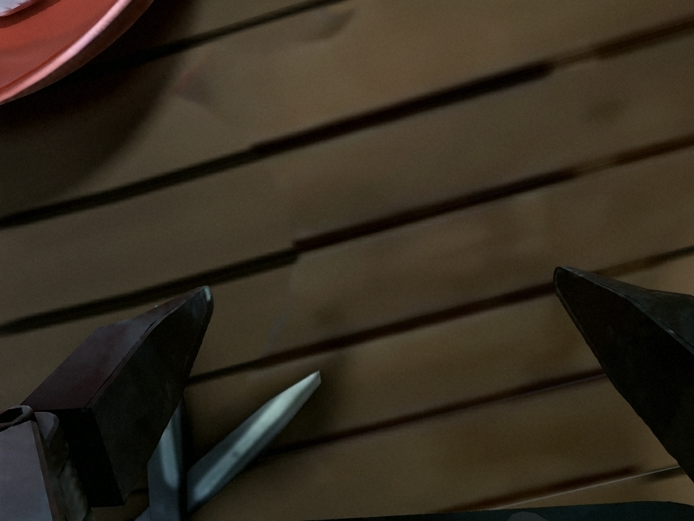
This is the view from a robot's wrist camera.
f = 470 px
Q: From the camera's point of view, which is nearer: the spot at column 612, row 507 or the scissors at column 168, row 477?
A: the spot at column 612, row 507
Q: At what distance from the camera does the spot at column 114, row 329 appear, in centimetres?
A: 9.5 centimetres
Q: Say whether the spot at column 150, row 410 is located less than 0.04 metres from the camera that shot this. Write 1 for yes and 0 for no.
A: 0
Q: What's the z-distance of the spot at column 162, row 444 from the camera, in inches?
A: 10.9 inches
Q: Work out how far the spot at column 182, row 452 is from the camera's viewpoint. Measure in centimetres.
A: 27.7 centimetres
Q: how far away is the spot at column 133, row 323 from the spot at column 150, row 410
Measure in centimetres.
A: 1.8 centimetres
